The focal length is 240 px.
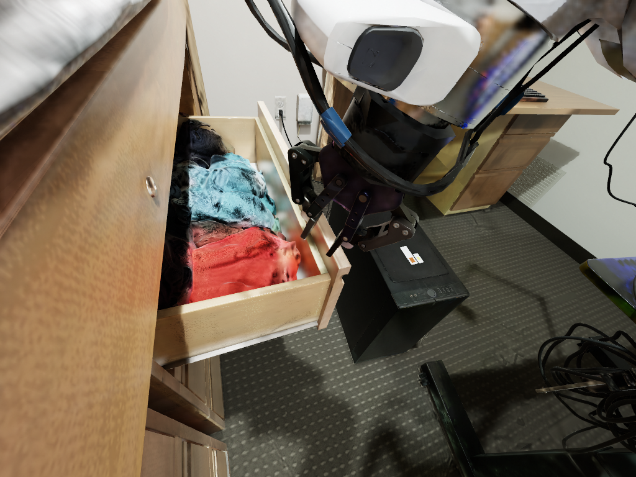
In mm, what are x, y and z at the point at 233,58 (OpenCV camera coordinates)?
(-435, -922, 1230)

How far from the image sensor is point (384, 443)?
787mm

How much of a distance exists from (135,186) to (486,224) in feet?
6.634

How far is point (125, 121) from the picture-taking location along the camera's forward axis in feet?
0.510

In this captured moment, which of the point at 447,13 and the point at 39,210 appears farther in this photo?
the point at 447,13

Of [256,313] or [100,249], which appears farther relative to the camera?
[256,313]

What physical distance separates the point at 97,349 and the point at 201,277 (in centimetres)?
32.1

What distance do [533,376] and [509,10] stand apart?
1.401 meters

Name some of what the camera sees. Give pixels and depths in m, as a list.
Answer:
- brownish-red cloth (200, 230): 0.477 m
- blue cloth (236, 184): 0.544 m

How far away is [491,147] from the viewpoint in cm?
132.2

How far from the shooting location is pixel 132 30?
0.730 ft

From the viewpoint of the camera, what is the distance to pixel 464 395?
91.9 cm

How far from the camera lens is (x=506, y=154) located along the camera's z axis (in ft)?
4.523

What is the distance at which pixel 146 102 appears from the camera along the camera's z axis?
8.27 inches

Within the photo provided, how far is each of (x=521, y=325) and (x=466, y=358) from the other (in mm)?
397

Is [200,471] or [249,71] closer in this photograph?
[200,471]

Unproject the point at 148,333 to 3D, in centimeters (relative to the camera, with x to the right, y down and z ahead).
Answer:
(-9.8, 5.5, 13.9)

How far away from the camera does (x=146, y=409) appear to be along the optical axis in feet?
0.401
